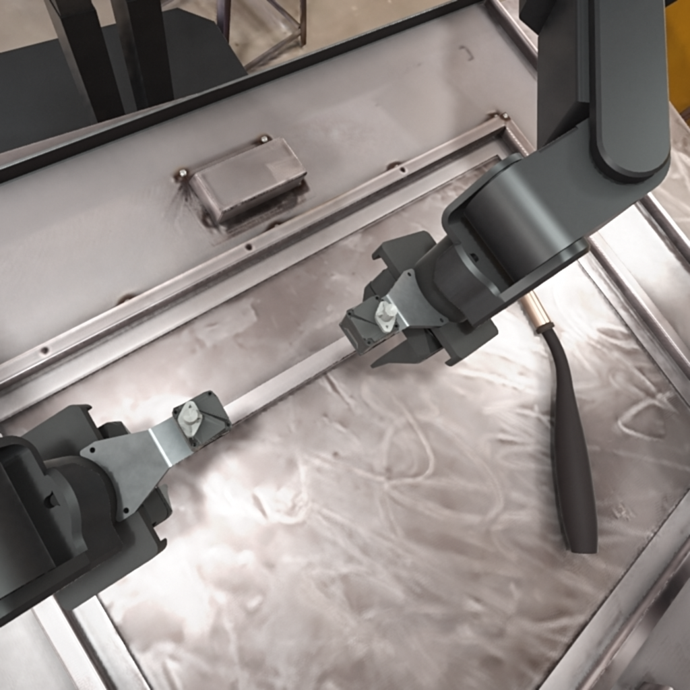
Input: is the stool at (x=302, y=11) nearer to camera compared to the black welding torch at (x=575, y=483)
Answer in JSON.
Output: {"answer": false}
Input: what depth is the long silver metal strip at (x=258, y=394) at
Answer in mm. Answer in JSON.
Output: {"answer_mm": 440}
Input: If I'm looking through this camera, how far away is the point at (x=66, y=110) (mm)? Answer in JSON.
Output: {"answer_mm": 1007}
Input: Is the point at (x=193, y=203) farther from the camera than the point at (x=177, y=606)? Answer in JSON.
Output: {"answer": true}
